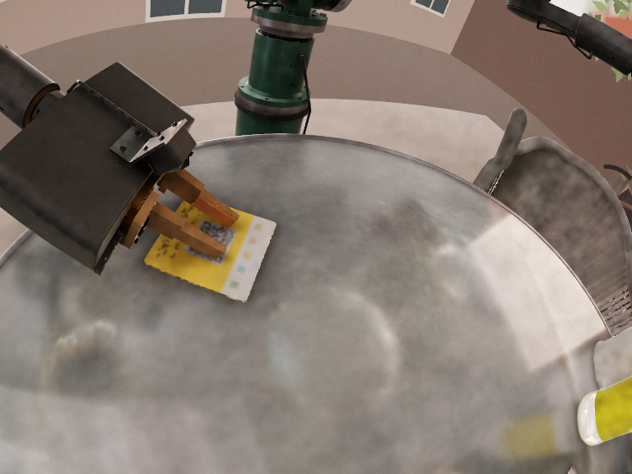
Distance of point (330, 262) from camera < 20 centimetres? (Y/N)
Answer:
N
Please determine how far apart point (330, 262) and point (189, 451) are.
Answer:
17.3 centimetres
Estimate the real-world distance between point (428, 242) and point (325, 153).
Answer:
15.4 centimetres
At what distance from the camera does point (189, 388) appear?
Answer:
15.1 centimetres
